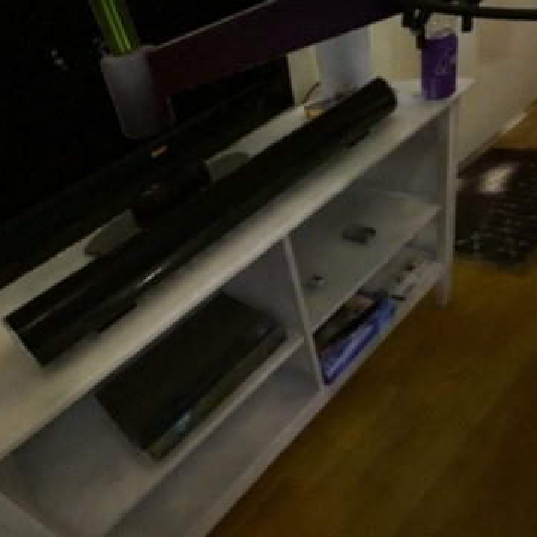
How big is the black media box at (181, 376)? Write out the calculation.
Real size ~ 35.3 cm
Endpoints: (122, 432), (253, 308)
Apparent size = sqrt((253 - 122)**2 + (432 - 308)**2) = 180 px
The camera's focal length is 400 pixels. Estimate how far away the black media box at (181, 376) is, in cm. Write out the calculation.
Depth = focal length * real size / apparent size = 400 * 35.3 / 180 = 78.4 cm
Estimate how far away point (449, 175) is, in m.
1.002
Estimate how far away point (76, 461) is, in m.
0.753
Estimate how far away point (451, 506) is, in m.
0.835
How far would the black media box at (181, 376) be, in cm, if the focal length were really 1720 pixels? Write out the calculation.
Depth = focal length * real size / apparent size = 1720 * 35.3 / 180 = 337.3 cm
